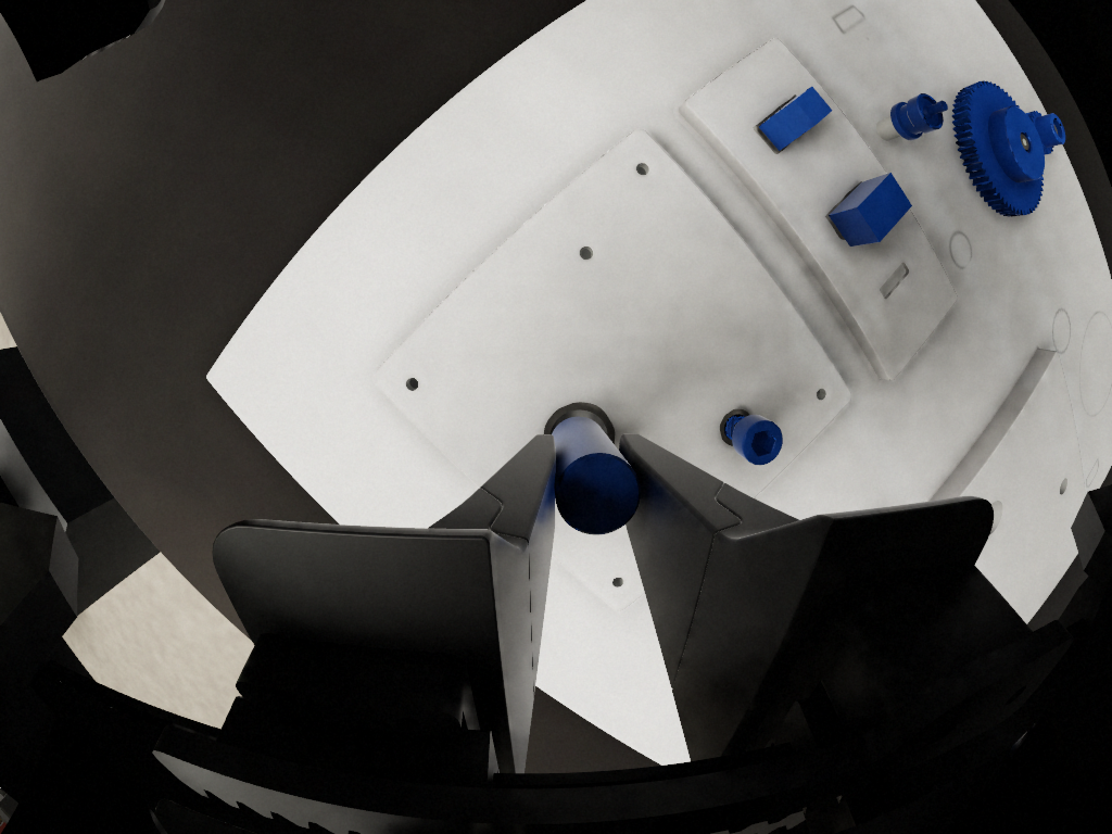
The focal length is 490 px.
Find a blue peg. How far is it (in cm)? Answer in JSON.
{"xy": [611, 485], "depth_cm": 8.9}
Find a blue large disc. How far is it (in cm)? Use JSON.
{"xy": [980, 134], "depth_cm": 12.0}
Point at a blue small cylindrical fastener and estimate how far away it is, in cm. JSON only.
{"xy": [762, 441], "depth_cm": 12.9}
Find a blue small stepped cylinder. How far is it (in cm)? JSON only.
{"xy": [920, 112], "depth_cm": 10.4}
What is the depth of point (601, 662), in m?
0.169
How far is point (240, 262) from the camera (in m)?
0.138
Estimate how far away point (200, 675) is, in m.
1.181
